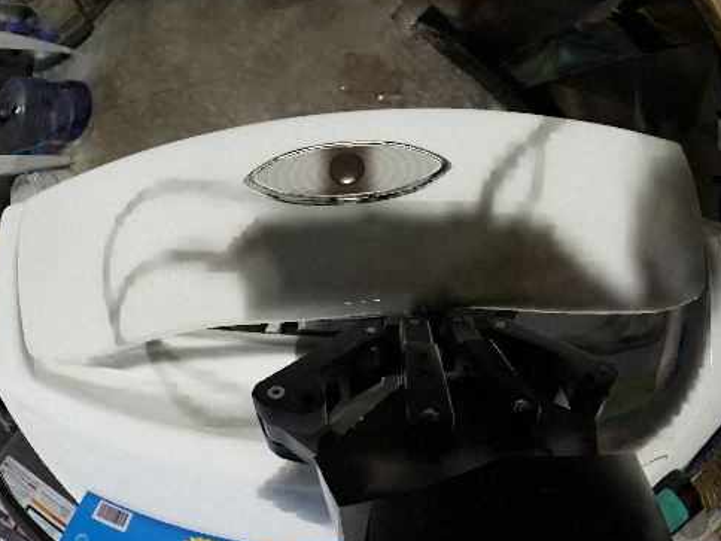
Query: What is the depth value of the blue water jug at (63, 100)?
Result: 65.8 centimetres
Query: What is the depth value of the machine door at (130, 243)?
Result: 13.9 centimetres
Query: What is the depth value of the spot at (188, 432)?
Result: 14.0 centimetres
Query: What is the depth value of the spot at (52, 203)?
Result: 14.9 centimetres
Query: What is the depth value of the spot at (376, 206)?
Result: 13.9 centimetres
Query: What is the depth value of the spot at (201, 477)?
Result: 13.9 centimetres
